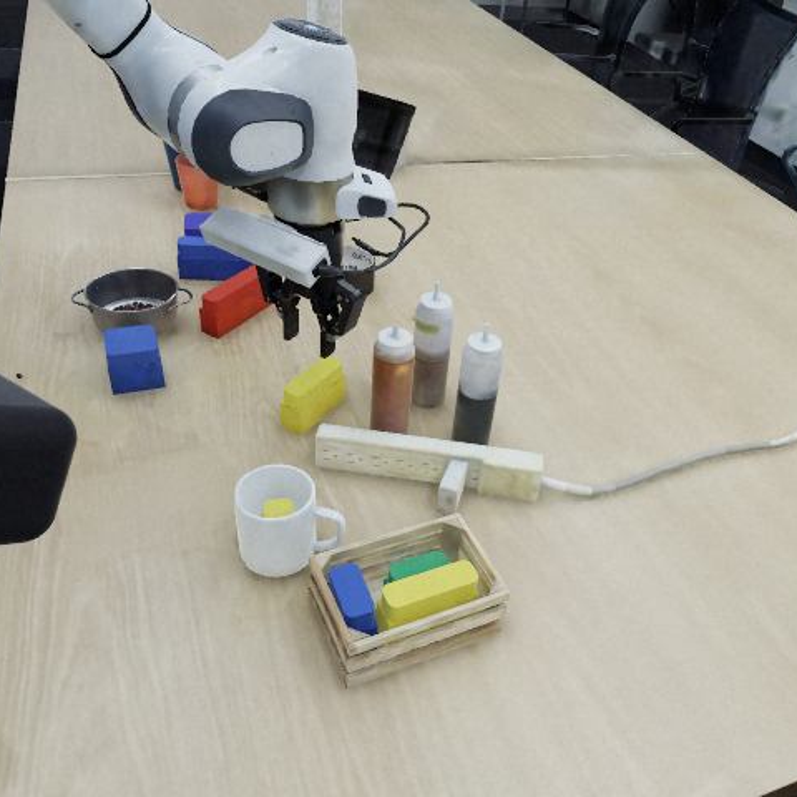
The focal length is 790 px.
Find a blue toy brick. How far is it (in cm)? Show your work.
Pixel: (123, 357)
Edge pixels: (129, 327), (138, 391)
Apparent size = √((138 − 129)² + (391 − 327)²) = 65 px
Real size ≈ 8.2 cm
Depth = focal length × real size / apparent size = 790 × 8.2 / 65 = 99.7 cm
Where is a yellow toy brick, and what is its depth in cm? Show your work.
Pixel: (303, 397)
Edge pixels: (280, 421), (341, 369)
Apparent size = √((341 − 280)² + (421 − 369)²) = 80 px
Real size ≈ 10.0 cm
Depth = focal length × real size / apparent size = 790 × 10.0 / 80 = 98.8 cm
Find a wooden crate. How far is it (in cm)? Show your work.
Pixel: (346, 648)
Edge pixels: (320, 626), (491, 562)
Apparent size = √((491 − 320)² + (626 − 562)²) = 183 px
Real size ≈ 17.2 cm
Depth = focal length × real size / apparent size = 790 × 17.2 / 183 = 74.3 cm
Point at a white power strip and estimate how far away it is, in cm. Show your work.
Pixel: (377, 455)
Edge pixels: (315, 445), (541, 478)
Apparent size = √((541 − 315)² + (478 − 445)²) = 228 px
Real size ≈ 26.1 cm
Depth = focal length × real size / apparent size = 790 × 26.1 / 228 = 90.4 cm
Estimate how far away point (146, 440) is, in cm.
92.8
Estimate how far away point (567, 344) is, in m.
1.197
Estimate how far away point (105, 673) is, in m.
0.690
